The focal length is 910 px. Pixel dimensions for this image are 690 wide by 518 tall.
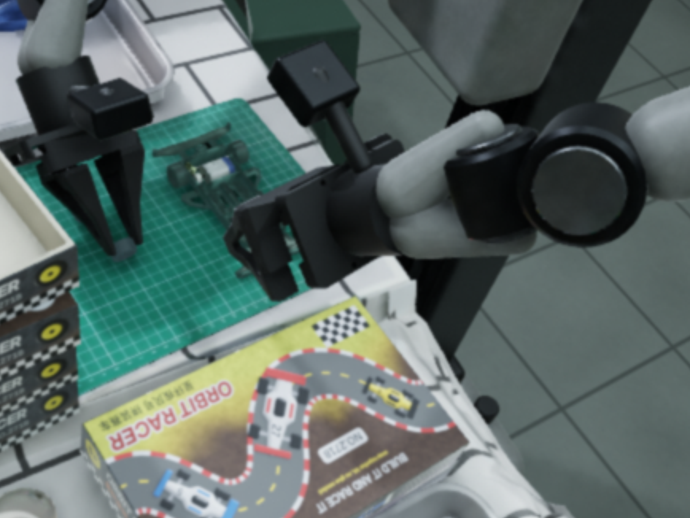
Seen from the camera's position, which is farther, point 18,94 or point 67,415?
point 18,94

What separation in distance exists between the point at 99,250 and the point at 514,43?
15.30 inches

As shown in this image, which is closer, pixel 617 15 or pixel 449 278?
pixel 617 15

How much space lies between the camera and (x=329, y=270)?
0.576 metres

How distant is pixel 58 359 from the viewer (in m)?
0.574

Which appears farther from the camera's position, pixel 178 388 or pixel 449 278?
pixel 449 278

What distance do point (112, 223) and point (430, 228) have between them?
32.9 cm

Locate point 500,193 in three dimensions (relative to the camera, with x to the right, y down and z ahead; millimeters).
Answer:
(85, -36, 501)

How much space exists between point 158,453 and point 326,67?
266mm

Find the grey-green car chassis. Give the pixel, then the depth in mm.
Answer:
(220, 164), 794 mm

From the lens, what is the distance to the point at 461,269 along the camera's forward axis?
117.0cm

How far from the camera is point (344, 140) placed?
561 millimetres

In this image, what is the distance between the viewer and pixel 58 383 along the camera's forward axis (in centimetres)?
59.5

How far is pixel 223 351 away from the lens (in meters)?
0.703

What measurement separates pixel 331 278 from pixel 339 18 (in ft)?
3.617

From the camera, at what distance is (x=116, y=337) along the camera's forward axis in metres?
0.688

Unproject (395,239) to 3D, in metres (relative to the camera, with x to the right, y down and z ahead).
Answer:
(0.030, -0.012, 0.544)

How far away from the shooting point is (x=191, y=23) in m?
0.938
